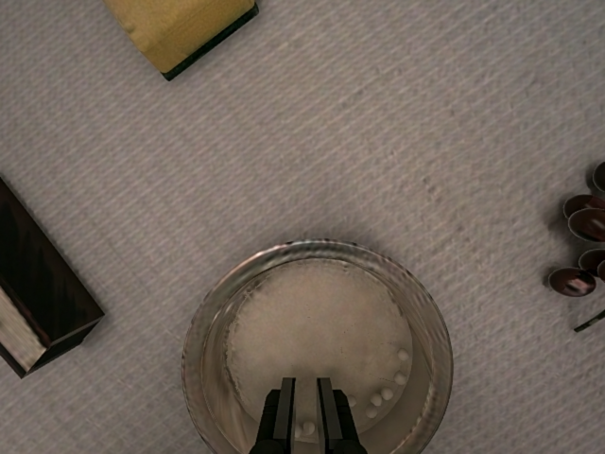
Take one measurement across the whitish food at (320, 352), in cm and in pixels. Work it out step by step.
Actual span ~ 3.1 cm
Edge pixels: (288, 357), (342, 349)
Span in pixels = sqrt((342 - 288)**2 + (357 - 349)**2) = 55 px
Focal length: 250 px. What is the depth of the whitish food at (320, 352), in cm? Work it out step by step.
Depth = focal length * actual span / span in pixels = 250 * 3.1 / 55 = 14.1 cm
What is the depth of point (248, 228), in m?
0.157
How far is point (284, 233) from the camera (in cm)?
15.8
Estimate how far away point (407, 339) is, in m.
0.139
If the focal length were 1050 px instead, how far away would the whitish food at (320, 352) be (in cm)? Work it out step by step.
Depth = focal length * actual span / span in pixels = 1050 * 3.1 / 55 = 59.2 cm
